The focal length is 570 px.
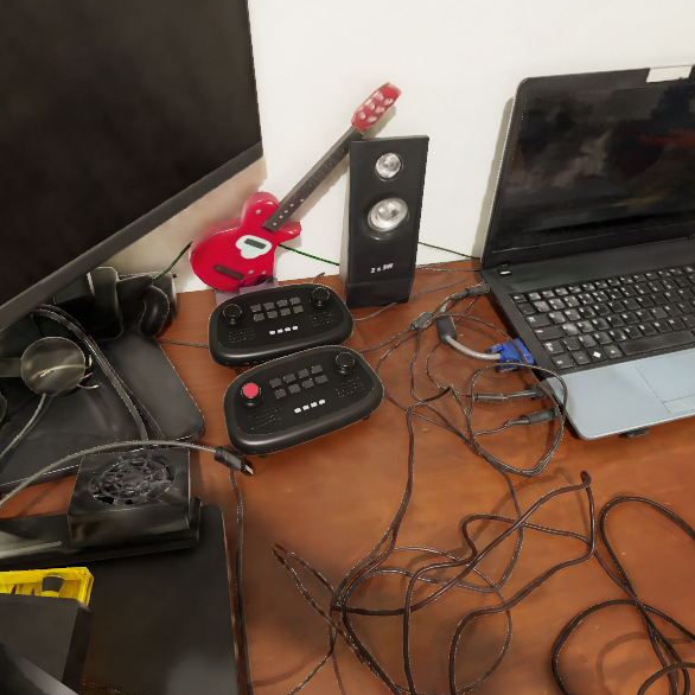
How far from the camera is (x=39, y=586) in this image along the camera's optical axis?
1.211 ft

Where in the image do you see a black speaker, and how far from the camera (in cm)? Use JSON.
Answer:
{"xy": [376, 262], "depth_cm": 61.1}

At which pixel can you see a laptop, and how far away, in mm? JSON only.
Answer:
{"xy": [620, 220], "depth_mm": 685}

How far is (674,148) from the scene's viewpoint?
24.89 inches

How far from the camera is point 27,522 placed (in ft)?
1.451

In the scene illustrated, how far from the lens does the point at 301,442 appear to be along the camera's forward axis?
1.706 ft

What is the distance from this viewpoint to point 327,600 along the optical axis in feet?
1.500

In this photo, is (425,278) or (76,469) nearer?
(76,469)

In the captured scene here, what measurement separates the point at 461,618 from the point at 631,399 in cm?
27.6

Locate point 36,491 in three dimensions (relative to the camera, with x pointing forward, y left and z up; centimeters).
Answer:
(49.8, 26.9, -12.3)

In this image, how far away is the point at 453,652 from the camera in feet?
1.405

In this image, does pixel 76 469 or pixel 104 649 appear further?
pixel 76 469

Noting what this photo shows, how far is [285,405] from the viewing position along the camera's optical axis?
52.5 centimetres

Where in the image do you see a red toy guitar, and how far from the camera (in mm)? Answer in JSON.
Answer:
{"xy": [242, 260], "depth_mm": 609}

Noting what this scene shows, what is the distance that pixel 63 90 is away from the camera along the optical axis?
33.2 cm

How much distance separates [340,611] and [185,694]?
12.3 cm

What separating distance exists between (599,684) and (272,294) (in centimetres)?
43.8

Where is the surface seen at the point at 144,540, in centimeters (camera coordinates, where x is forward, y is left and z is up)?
(42.3, 14.8, -13.9)

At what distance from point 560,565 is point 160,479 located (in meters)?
0.332

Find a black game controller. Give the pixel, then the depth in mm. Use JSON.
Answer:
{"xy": [289, 402], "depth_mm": 527}

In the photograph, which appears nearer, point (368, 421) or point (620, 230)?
point (368, 421)
